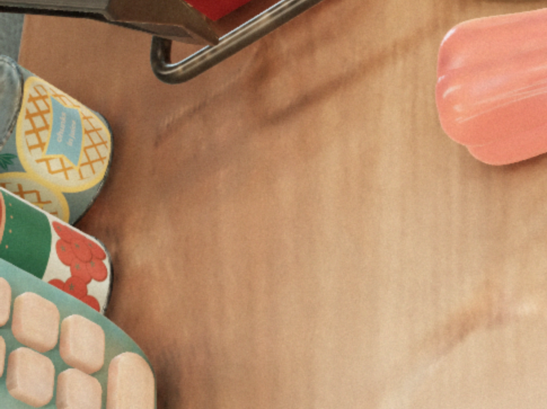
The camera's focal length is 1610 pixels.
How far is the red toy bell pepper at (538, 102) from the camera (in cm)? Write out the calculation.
Physical size ≈ 4.7 cm
Edges: (524, 12), (546, 151)
Size in pixels = sqrt((546 - 524)^2 + (151 - 12)^2) = 141 px
Depth = focal length * physical size / size in pixels = 1610 * 4.7 / 141 = 53.7 cm
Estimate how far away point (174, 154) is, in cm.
66.9
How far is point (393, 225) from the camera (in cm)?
57.3
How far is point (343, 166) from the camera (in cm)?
60.3
